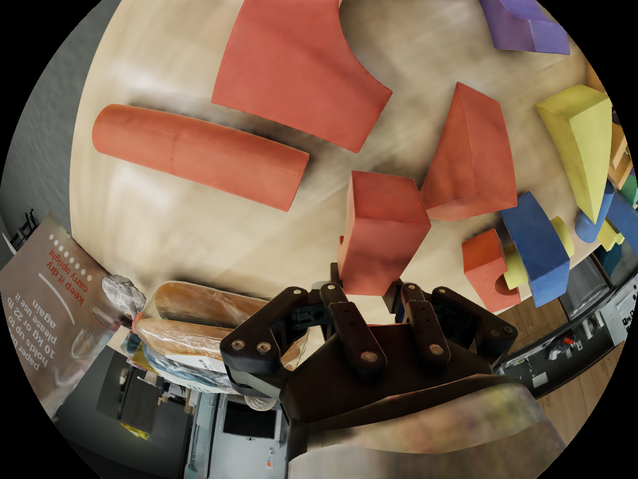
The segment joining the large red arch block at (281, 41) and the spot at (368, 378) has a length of 12.7cm.
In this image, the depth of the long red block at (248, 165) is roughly 10.6cm.
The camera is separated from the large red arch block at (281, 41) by 6.3cm.
